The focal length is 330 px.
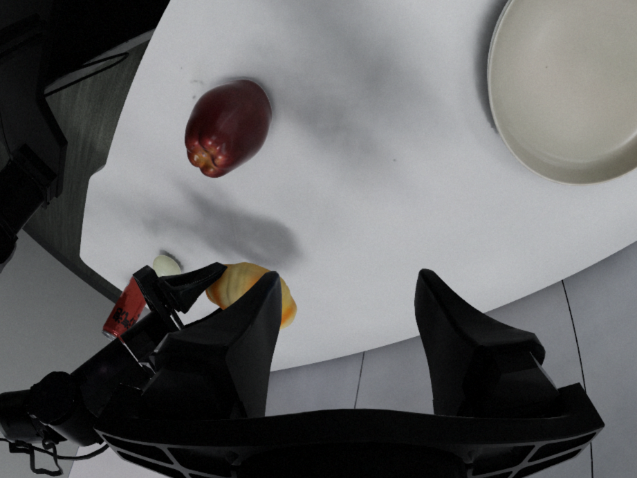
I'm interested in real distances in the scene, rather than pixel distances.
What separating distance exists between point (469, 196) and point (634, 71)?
8.46 inches

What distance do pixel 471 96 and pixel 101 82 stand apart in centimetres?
155.1

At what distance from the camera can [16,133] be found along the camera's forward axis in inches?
15.40

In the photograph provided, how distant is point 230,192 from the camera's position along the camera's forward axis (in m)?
0.384

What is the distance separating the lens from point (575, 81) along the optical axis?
0.190 meters

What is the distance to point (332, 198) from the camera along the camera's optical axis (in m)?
0.356

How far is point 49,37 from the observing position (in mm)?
261

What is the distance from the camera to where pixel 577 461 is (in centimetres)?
22.9

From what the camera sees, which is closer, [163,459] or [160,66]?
[163,459]

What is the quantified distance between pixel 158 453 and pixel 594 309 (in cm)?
47.2

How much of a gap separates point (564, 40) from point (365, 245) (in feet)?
1.023

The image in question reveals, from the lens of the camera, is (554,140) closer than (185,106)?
Yes

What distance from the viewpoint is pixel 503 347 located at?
72 millimetres

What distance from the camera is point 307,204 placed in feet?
1.216

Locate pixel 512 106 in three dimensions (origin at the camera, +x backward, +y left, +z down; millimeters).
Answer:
(-226, -163, -109)

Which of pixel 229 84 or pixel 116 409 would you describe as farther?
pixel 229 84

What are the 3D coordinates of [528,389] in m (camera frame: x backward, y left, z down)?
(-0.070, -0.055, 0.043)
